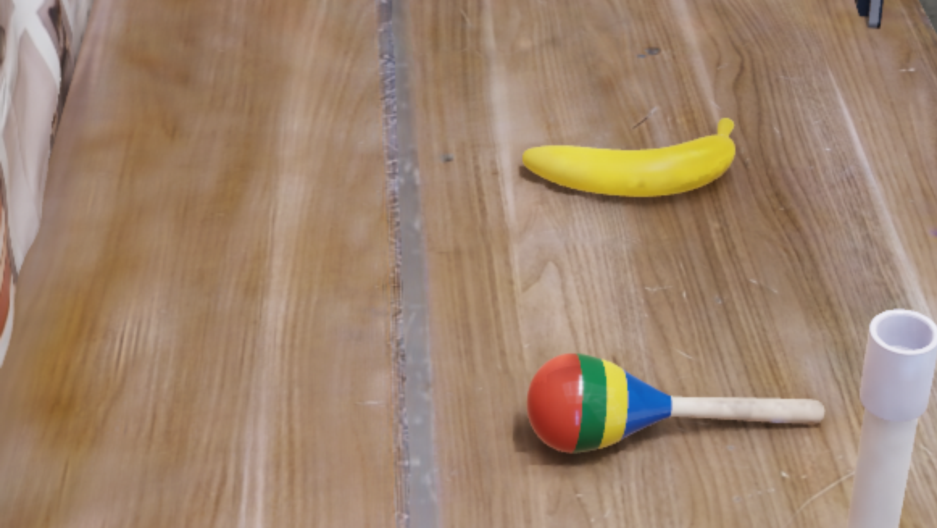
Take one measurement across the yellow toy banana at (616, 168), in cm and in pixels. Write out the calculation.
True size: about 14.5 cm
Opposite edges: (548, 179), (735, 150)
Apparent size = sqrt((735 - 548)^2 + (179 - 150)^2) = 189 px
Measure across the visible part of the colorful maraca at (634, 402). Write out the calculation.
True size: about 19.1 cm
Opposite edges: (527, 402), (820, 402)
Apparent size = 820 - 527 = 293 px
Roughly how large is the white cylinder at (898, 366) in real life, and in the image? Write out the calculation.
True size: about 5.5 cm
Opposite edges: (890, 421), (908, 310)
Apparent size = sqrt((908 - 890)^2 + (421 - 310)^2) = 112 px
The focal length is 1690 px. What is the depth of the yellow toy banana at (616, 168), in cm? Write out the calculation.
Distance = focal length * true size / apparent size = 1690 * 14.5 / 189 = 129.7 cm
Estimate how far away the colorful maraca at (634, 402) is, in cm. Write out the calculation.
Distance = focal length * true size / apparent size = 1690 * 19.1 / 293 = 110.2 cm
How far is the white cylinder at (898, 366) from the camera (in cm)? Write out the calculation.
Distance = focal length * true size / apparent size = 1690 * 5.5 / 112 = 83.0 cm
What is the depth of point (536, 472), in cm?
104.8
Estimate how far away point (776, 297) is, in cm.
119.5
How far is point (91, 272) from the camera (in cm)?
119.6
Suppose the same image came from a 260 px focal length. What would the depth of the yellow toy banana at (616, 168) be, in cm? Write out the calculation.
Distance = focal length * true size / apparent size = 260 * 14.5 / 189 = 19.9 cm
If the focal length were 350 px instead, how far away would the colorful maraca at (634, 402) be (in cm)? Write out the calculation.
Distance = focal length * true size / apparent size = 350 * 19.1 / 293 = 22.8 cm
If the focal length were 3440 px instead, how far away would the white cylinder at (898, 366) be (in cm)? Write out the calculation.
Distance = focal length * true size / apparent size = 3440 * 5.5 / 112 = 168.9 cm
